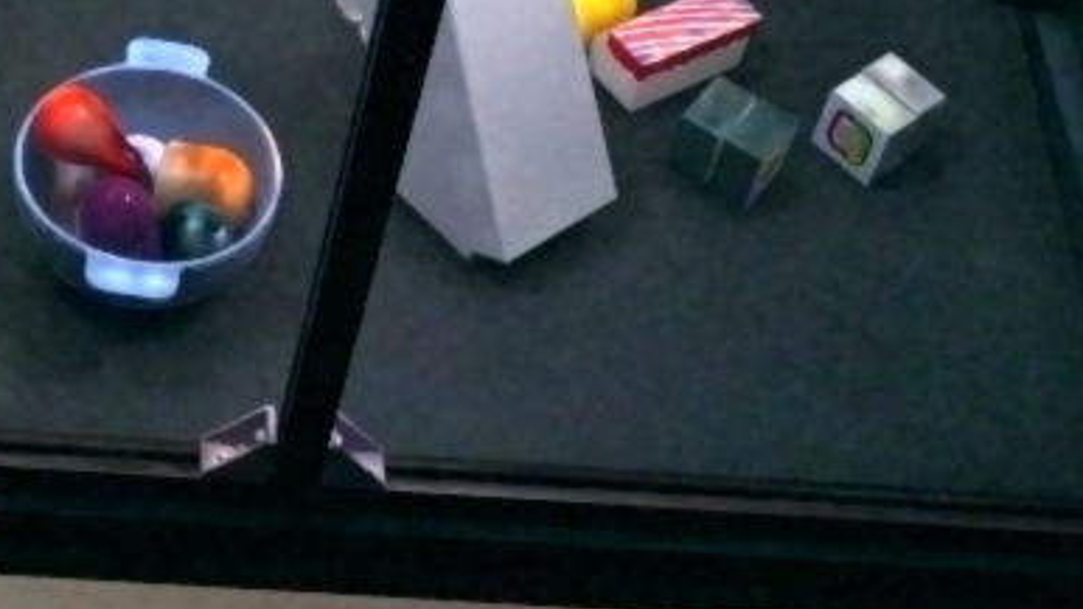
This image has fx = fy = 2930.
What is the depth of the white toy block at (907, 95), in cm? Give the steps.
Actual span: about 4.6 cm
Endpoints: (890, 53), (926, 139)
Span in pixels = sqrt((926 - 890)^2 + (139 - 53)^2) = 93 px
Distance from the camera = focal length * actual span / span in pixels = 2930 * 4.6 / 93 = 144.9 cm
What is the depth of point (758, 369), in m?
1.339
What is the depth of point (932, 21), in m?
1.507
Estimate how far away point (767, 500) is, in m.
1.274
